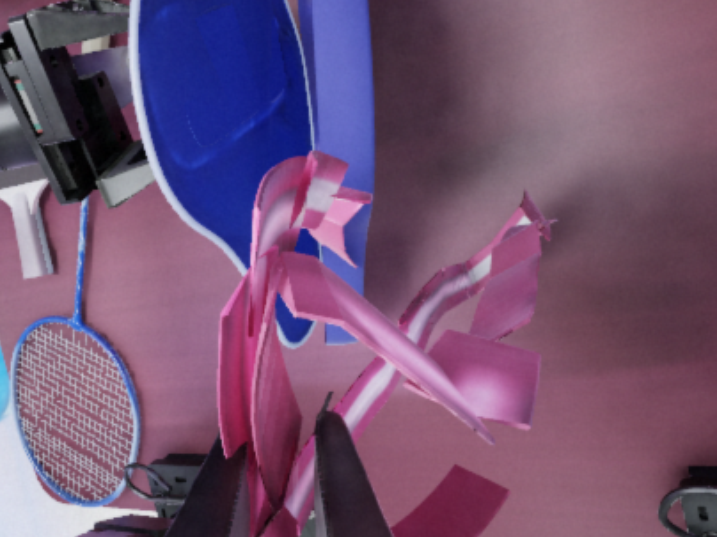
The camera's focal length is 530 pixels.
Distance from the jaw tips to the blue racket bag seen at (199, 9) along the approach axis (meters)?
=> 0.234 meters.
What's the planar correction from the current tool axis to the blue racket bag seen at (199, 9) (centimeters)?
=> Left 5.1 centimeters; up 3.8 centimeters.
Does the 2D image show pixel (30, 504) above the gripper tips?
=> No.
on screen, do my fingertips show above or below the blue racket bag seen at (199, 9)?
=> Below.
